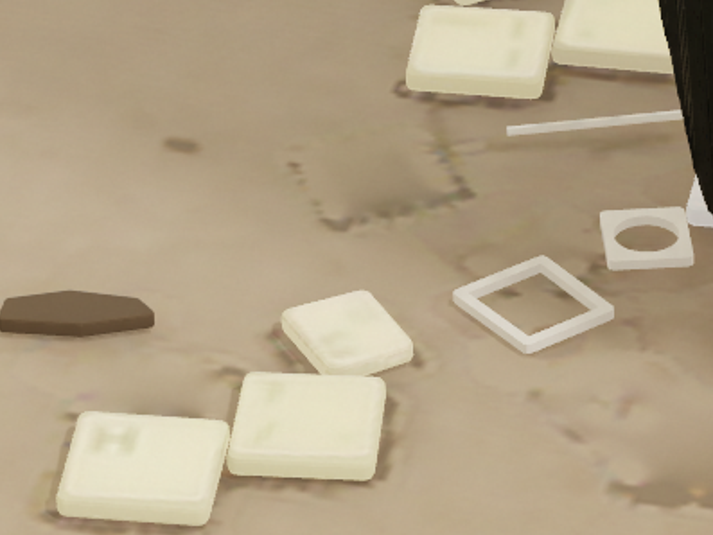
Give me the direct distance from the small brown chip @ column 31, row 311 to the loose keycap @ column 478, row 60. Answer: 6.6 centimeters
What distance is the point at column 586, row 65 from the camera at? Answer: 55.1 centimeters
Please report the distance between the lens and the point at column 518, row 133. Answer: 53.8 centimeters
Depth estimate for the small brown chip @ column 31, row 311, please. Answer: 51.1 centimeters
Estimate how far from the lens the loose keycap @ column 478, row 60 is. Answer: 54.9 centimeters
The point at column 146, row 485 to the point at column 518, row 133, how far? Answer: 7.4 centimeters
